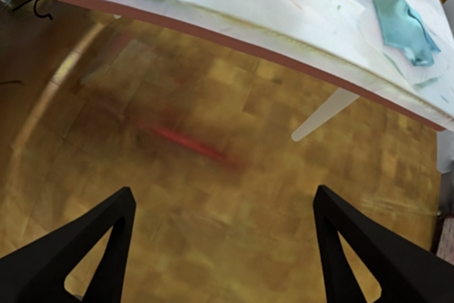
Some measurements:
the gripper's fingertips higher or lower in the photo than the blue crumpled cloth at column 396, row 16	lower
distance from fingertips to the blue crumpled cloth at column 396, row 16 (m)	0.355
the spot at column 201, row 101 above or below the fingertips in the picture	above
